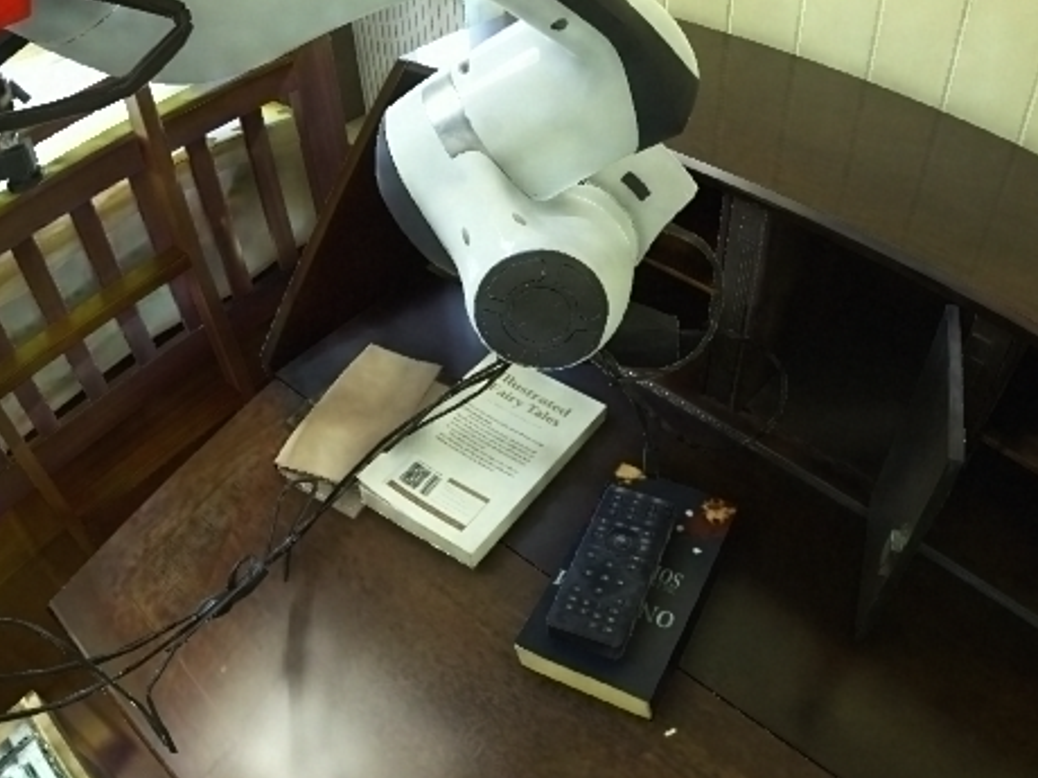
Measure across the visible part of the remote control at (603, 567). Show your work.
True span ≈ 5.9 cm
Edge pixels: (575, 556), (649, 585)
Apparent span = √((649 − 575)² + (585 − 556)²) = 79 px
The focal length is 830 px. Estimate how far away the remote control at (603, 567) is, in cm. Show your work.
Depth = focal length × true span ÷ apparent span = 830 × 5.9 ÷ 79 = 62.0 cm
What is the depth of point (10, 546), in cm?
126.7
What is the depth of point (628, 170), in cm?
50.0
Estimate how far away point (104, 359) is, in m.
1.21
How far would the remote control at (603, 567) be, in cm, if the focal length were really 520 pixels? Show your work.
Depth = focal length × true span ÷ apparent span = 520 × 5.9 ÷ 79 = 38.8 cm
